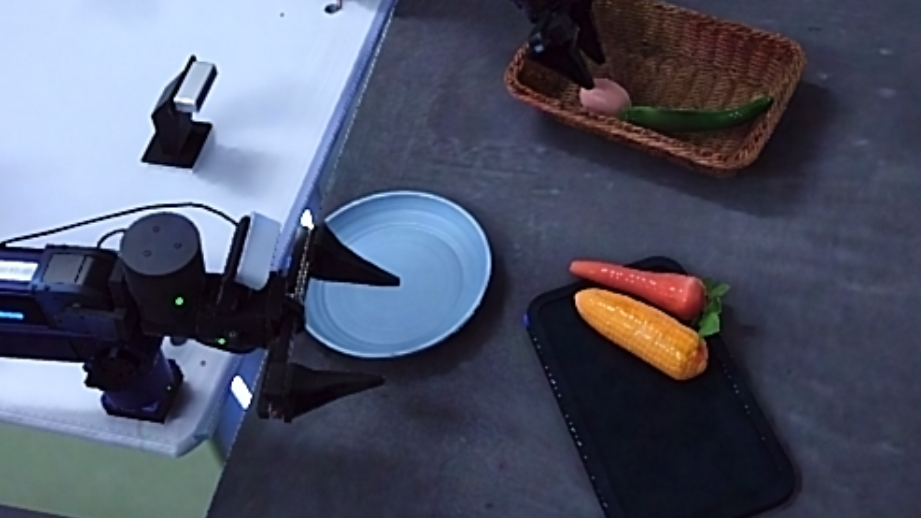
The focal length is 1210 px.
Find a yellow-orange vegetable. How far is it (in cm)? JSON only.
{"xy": [645, 331], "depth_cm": 109.3}
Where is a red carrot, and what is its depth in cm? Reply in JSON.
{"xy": [688, 303], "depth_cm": 111.5}
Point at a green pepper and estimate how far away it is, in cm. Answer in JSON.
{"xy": [694, 120], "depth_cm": 128.1}
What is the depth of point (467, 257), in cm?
121.8
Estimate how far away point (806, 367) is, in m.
1.11
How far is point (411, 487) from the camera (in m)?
1.06
